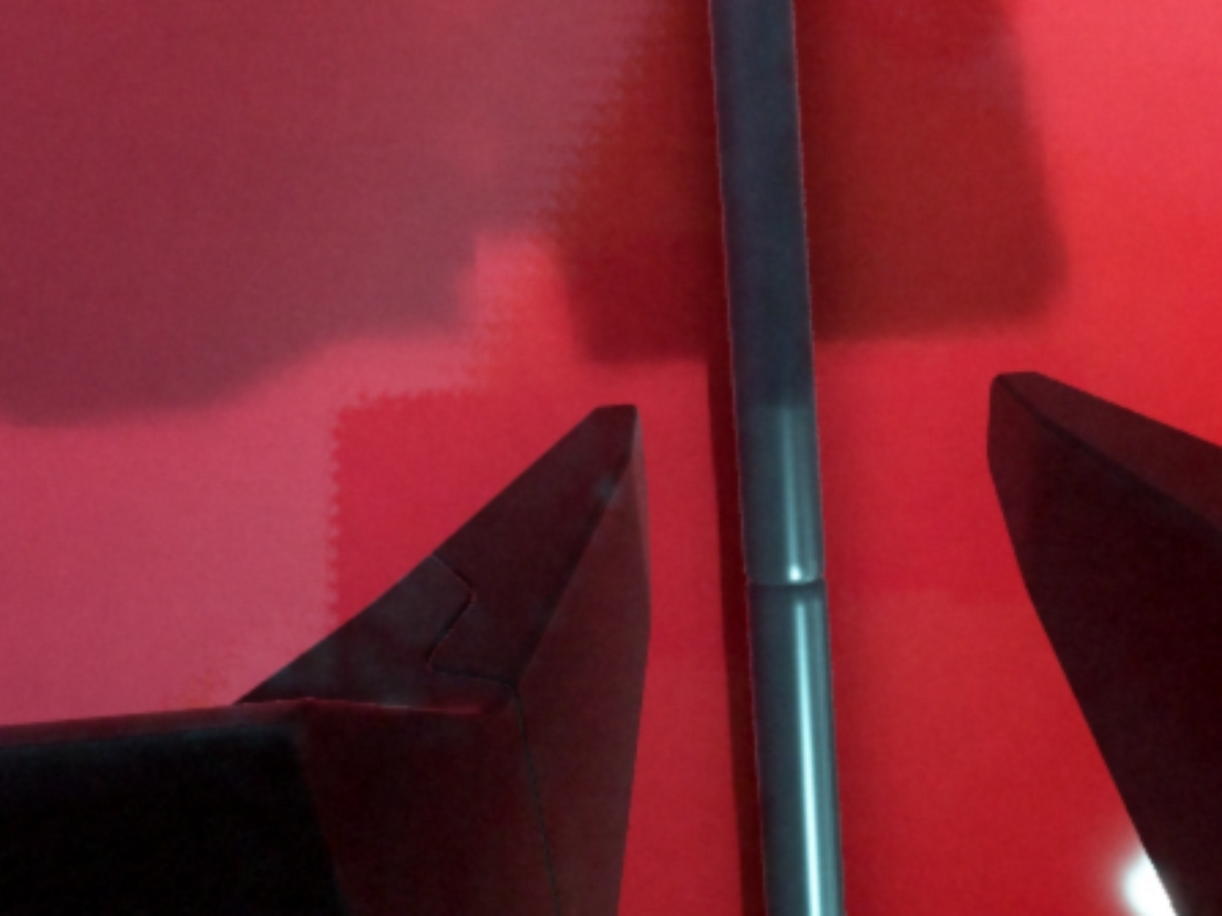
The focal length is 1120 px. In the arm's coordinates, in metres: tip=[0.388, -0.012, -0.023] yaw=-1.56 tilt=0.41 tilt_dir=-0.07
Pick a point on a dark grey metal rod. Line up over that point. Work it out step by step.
Dark grey metal rod: at (772, 389)
Where the gripper would land: (780, 412)
Gap right in the image ≈ -0.001 m
Gap up in the image ≈ 0.003 m
Image right, in the arm's axes = (cos(yaw), sin(yaw)) = (cos(-1.56), sin(-1.56)) = (0.011, -1.000)
Image up, in the arm's axes = (-sin(yaw), cos(yaw)) = (1.000, 0.011)
Move = gap right × image right + gap up × image up = -0.001 × (0.011, -1.000) + 0.003 × (1.000, 0.011) = (0.003, 0.001) m
Target = tip + move = (0.388, -0.012) + (0.003, 0.001) = (0.391, -0.011) m
Length of the move = √(0.003² + 0.001²) = 0.003 m
Lined up before moving (within 0.02 m)? 0.003 < 0.02, so yes
